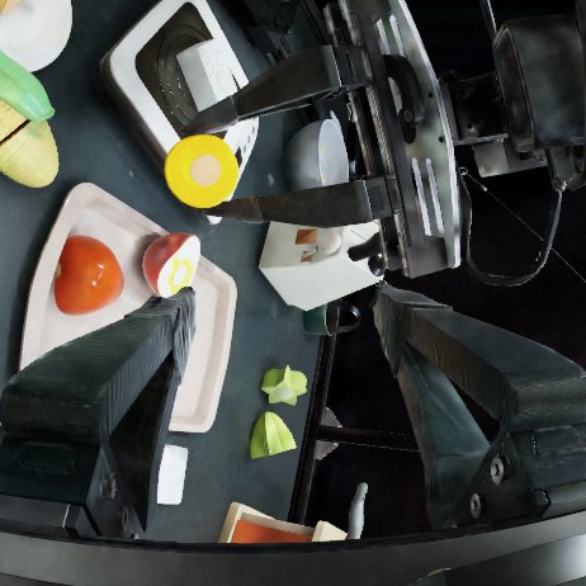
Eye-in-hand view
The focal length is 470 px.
Distance of the dark green cylinder @ [321, 324] from the lens in centimetres?
63 centimetres.

Check whether the distance from the camera to pixel [274, 466] is below 45 centimetres.
No.

closest to cam between pixel [22, 255] and pixel [216, 346]?
Pixel [22, 255].

Estimate how far from the lens pixel [146, 566] is. Answer in centimetres.
6 centimetres.

Less than 14 centimetres between the lens and pixel [36, 127]?
No.

Give me the range from the camera to pixel [146, 377]. Answer in centimetres.
10 centimetres.

From the viewpoint of this shot, is pixel [264, 529] under 67 centimetres away?
Yes.

The dark green cylinder @ [321, 324] and pixel [264, 529]: distance in centimetres?
28 centimetres.

